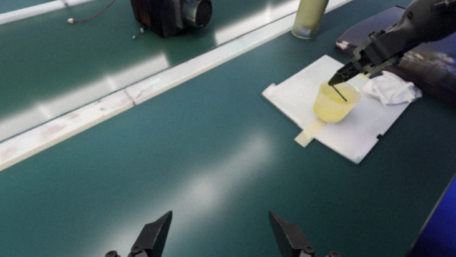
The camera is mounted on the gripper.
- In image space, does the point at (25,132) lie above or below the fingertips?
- Above
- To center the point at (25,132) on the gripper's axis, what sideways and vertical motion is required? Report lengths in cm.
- Left by 32.2 cm, up by 5.0 cm
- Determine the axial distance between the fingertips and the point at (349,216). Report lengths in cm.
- 6.7 cm
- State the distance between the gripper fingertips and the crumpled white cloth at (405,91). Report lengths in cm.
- 42.3 cm
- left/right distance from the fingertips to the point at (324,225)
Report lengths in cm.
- Right by 12.9 cm
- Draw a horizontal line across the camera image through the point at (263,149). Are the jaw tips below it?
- Yes
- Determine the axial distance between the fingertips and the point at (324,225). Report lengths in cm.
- 6.0 cm
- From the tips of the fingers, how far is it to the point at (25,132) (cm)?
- 36.4 cm
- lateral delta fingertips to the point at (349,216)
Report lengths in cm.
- Right by 16.4 cm
